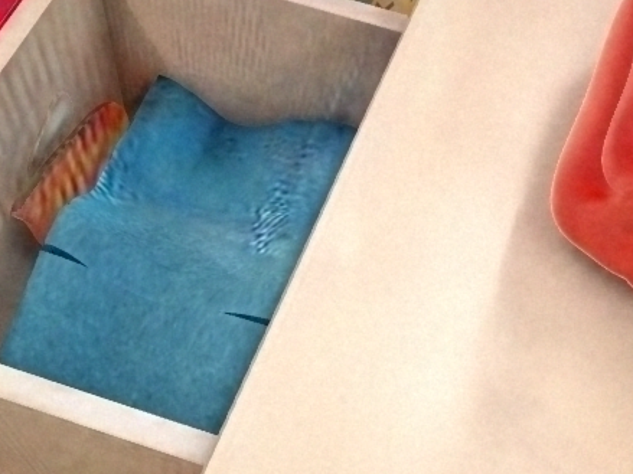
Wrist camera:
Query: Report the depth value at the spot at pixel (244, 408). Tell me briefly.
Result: From the viewpoint of this photo, the spot at pixel (244, 408) is 4.5 inches away.
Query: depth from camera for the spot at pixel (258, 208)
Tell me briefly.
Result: From the lens, the spot at pixel (258, 208) is about 8.0 inches away.
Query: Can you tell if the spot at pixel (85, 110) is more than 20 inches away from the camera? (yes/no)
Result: No
